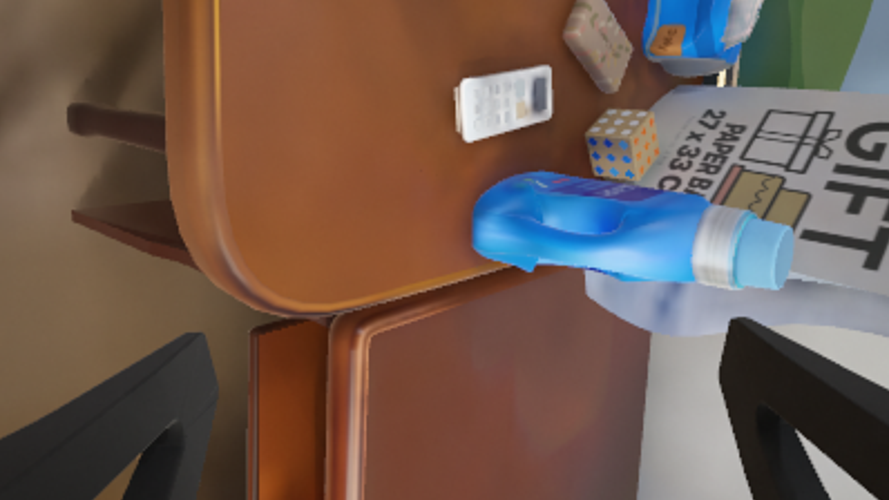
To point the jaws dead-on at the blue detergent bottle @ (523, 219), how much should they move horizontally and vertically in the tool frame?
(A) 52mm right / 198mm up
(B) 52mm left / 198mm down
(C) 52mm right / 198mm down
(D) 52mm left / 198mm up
C

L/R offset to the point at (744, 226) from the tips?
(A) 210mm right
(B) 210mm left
A

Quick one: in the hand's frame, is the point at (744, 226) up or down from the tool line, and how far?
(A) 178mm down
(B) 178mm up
A

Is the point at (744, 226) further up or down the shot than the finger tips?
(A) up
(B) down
A

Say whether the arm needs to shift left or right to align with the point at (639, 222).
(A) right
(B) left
A

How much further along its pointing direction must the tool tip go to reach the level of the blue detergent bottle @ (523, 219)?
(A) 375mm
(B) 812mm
A

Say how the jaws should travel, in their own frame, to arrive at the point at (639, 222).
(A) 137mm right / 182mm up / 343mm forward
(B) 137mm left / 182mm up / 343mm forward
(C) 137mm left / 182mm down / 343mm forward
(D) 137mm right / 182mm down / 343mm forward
D

